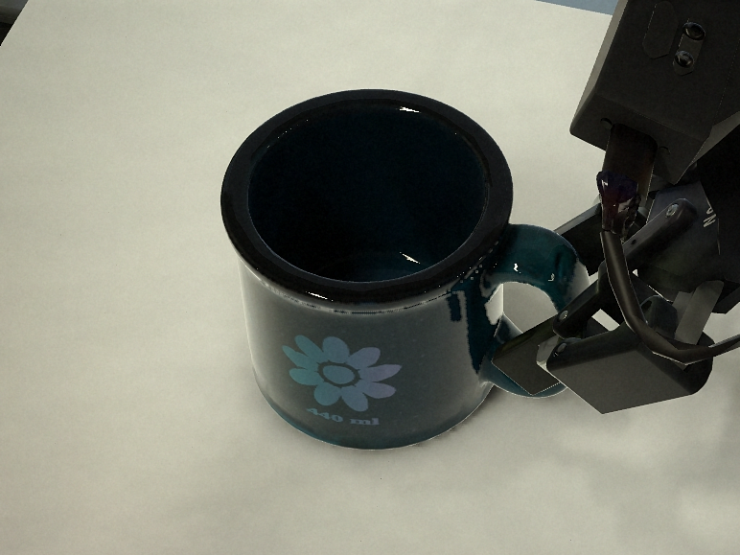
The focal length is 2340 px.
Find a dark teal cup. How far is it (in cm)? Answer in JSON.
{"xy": [362, 351], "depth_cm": 82.5}
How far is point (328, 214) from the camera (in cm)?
89.7
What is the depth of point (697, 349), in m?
0.640
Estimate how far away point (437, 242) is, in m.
0.904
